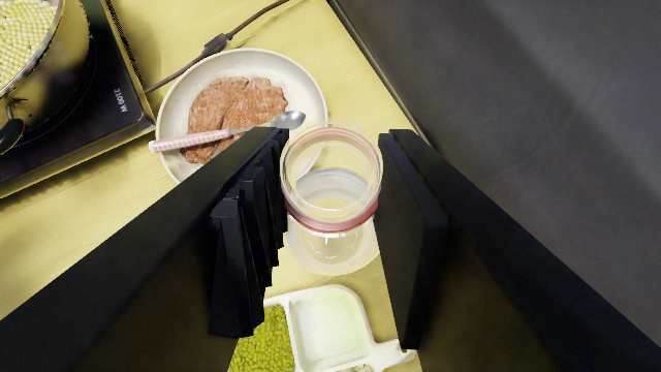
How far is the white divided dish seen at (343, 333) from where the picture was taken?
Approximately 0.304 m.
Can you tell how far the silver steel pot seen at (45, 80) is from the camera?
0.268 m.
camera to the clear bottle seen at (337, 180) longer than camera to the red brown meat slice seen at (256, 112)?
No.
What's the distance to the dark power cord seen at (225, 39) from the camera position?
It's roughly 0.367 m from the lens.
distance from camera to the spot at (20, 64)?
Looks like 0.330 m.
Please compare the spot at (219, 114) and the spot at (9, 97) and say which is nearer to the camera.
The spot at (9, 97) is closer.
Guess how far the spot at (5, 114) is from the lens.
It's about 0.258 m away.
